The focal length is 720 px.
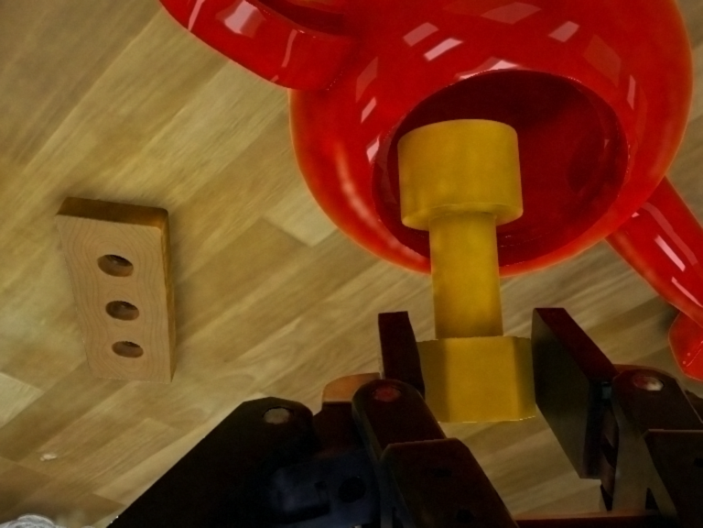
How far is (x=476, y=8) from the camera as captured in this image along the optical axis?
0.144 m

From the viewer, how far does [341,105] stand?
160mm

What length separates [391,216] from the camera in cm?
18.5

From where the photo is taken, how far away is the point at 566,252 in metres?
0.188

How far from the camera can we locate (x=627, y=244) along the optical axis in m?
0.207

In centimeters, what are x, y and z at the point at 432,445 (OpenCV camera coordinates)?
(1.1, 2.5, 9.9)

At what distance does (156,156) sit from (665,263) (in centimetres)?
18.1

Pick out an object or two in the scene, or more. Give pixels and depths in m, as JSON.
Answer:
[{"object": "yellow toy bolt", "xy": [465, 206], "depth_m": 0.159}, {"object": "brown flat block", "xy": [145, 274], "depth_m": 0.305}]

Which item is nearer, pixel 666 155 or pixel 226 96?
pixel 666 155

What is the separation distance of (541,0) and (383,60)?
33 mm

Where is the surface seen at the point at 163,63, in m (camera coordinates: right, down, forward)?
(-0.063, -0.067, 0.244)

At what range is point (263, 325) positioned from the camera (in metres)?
0.349

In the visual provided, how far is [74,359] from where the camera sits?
0.370 meters

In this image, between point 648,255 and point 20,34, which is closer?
point 648,255

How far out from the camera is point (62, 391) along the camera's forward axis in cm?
39.2

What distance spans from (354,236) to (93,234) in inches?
5.57

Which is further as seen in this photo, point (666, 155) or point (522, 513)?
point (522, 513)

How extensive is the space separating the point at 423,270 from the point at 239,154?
0.107m
